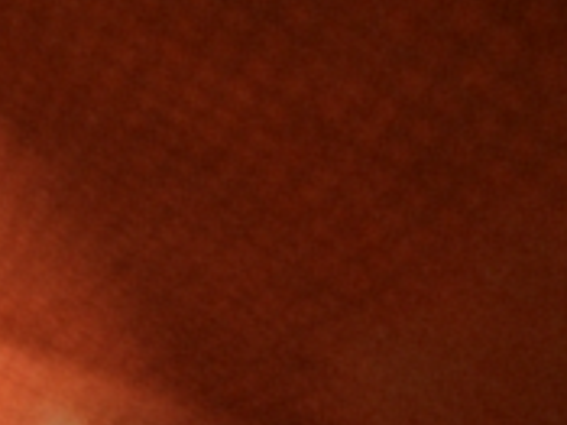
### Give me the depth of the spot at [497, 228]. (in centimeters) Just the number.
2.5

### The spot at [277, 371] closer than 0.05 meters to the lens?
yes

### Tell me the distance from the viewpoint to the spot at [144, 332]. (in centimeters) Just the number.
3.9

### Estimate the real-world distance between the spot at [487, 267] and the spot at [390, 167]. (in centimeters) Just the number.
0.3

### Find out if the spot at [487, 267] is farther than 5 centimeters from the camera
no

